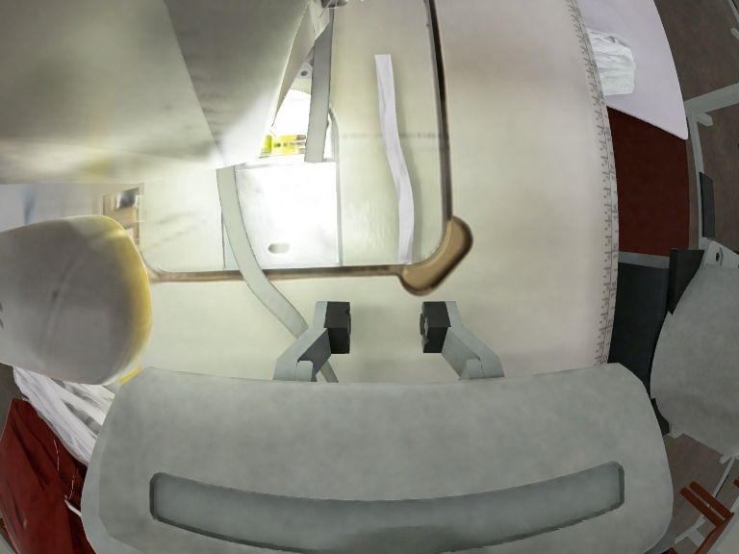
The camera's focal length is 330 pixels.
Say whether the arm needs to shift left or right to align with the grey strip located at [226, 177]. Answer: Left.
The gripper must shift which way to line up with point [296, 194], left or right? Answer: Left.
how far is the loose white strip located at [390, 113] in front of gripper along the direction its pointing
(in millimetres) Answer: 67 millimetres.
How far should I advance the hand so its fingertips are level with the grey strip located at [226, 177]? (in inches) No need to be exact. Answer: 2 inches.
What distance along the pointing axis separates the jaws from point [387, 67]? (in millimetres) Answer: 84 millimetres.
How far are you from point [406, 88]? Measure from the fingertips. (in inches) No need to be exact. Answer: 5 inches.
